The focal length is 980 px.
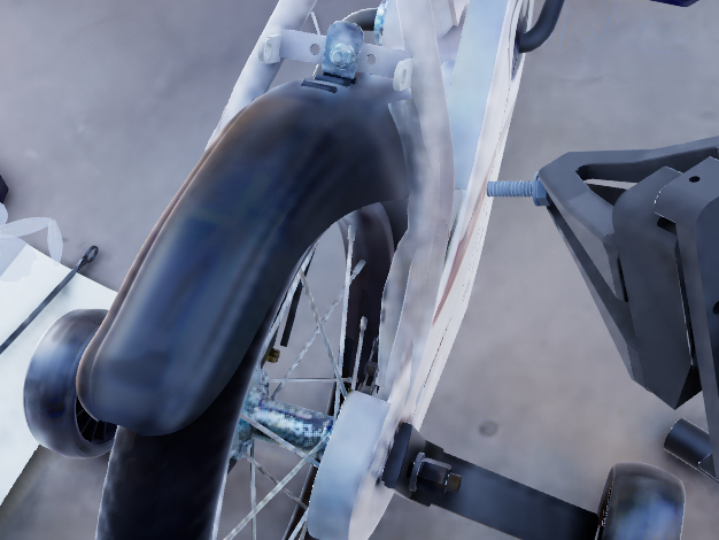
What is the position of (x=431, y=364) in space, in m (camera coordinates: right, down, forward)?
(0.039, 0.051, 0.536)

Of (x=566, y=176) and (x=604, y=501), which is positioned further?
(x=604, y=501)

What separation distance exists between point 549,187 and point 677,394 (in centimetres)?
7.9

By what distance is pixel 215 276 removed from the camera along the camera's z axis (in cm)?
35.8

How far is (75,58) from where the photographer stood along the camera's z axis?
0.909 m

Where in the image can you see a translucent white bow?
(5, 265)

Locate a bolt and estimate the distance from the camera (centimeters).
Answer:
[540,199], 33.3 centimeters

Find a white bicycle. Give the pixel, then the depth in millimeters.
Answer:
(167,359), 342 millimeters

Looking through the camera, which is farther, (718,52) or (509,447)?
(718,52)

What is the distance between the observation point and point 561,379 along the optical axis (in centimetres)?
71.4

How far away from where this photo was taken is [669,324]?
26.3 centimetres

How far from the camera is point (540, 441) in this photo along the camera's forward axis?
27.31 inches

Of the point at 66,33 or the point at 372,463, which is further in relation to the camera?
the point at 66,33

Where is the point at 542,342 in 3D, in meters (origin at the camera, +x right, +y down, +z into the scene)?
(0.134, 0.053, 0.728)

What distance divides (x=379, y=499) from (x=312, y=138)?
0.678 feet

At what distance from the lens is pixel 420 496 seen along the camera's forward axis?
1.780ft

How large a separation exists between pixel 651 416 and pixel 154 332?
1.477 ft

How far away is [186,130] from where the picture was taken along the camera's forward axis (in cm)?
85.5

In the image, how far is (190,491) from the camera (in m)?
0.372
